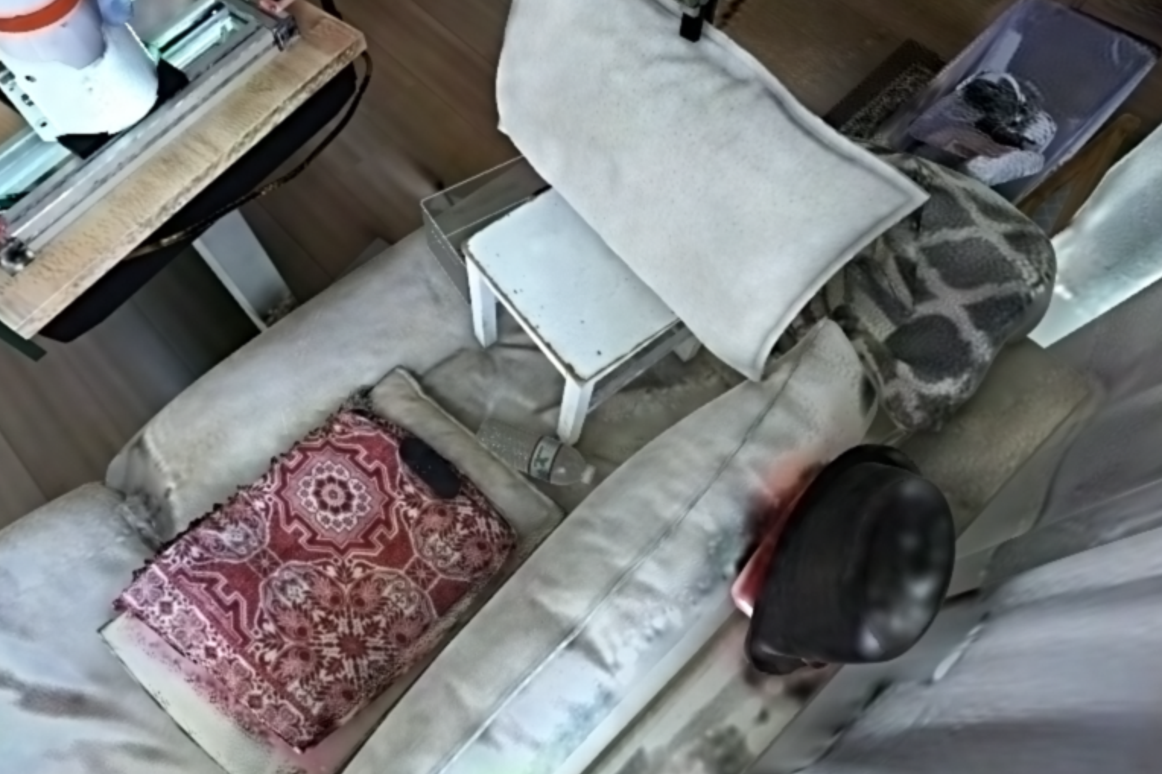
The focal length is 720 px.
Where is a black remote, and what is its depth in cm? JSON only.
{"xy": [414, 449], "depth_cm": 104.1}
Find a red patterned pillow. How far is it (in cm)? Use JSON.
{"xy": [339, 554], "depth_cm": 98.7}
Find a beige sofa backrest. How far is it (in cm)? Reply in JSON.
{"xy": [587, 618], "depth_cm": 73.2}
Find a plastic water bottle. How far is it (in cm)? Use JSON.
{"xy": [542, 453], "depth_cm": 110.8}
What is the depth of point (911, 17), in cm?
216.7
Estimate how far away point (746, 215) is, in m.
0.717
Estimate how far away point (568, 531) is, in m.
0.838
